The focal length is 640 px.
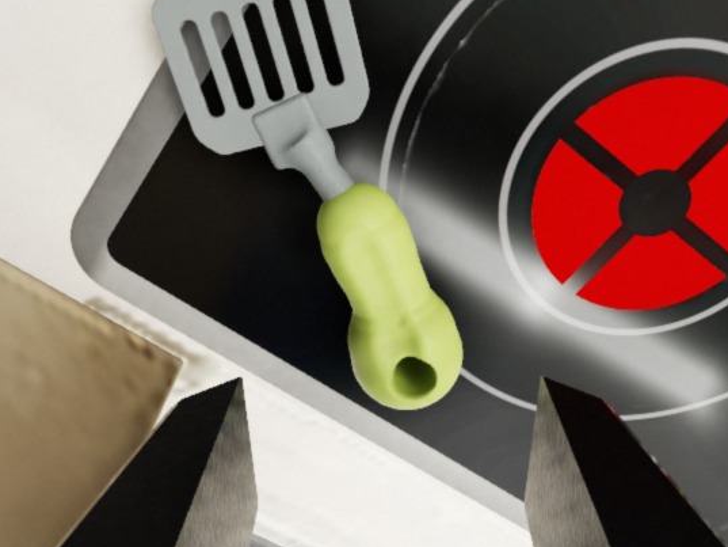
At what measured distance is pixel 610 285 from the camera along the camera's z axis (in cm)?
13.7

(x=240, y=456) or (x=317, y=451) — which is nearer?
(x=240, y=456)

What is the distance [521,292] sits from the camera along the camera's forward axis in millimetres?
138

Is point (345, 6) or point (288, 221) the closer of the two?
point (345, 6)

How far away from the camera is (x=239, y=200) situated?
0.427 ft

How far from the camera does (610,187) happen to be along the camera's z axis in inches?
4.99

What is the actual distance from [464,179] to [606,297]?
0.138 feet

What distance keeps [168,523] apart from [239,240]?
3.00 inches

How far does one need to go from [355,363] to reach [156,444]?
5.5 centimetres

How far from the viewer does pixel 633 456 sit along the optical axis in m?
0.073

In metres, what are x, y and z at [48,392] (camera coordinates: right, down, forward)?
(-0.058, 0.022, 0.120)

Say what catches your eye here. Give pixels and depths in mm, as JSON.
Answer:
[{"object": "spatula", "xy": [357, 236], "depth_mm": 115}]

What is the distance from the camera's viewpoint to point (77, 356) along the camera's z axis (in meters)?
0.131

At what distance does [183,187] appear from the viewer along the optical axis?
5.09 inches

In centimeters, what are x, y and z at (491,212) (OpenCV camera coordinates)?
(2.6, -1.2, 13.0)

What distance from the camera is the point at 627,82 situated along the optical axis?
118 millimetres

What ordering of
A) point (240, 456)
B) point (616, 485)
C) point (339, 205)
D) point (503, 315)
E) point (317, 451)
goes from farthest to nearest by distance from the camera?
point (317, 451) → point (503, 315) → point (339, 205) → point (240, 456) → point (616, 485)

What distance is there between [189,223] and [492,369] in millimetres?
75
